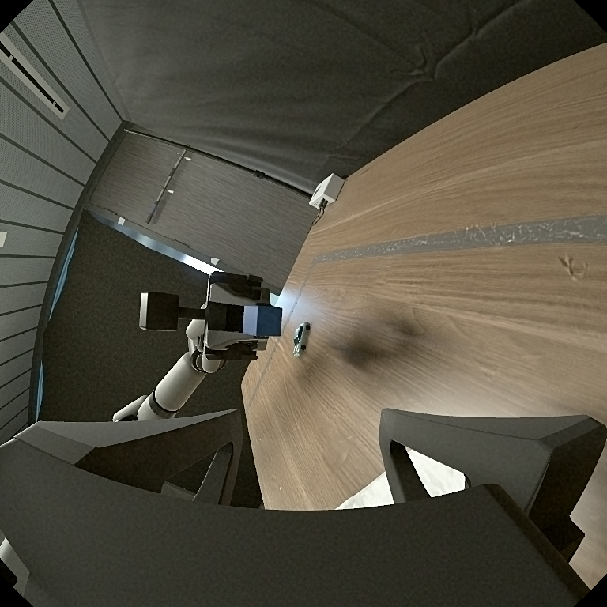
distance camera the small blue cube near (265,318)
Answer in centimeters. 23.2
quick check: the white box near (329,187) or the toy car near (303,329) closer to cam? toy car
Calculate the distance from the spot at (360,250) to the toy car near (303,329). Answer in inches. 7.2
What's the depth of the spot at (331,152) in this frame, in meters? 0.669
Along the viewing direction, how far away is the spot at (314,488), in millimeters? 295
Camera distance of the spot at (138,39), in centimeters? 36.8
